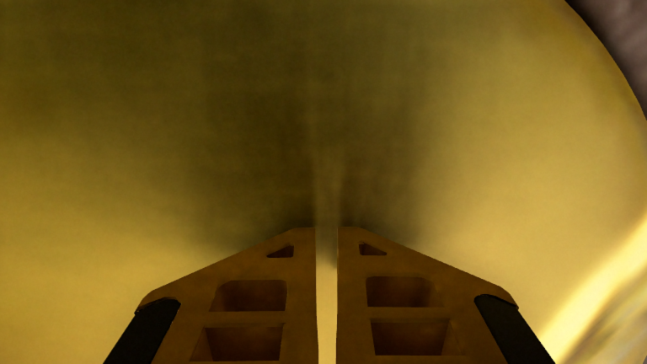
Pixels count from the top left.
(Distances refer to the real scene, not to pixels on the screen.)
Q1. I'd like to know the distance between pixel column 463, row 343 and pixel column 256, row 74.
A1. They're about 54 mm apart.

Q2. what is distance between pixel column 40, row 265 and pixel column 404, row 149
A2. approx 75 mm

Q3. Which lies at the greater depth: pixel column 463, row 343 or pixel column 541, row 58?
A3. Pixel column 541, row 58, it's more distant.

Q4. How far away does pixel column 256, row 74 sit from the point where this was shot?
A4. Estimated at 89 mm.

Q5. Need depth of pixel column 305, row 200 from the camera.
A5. The depth is 103 mm.

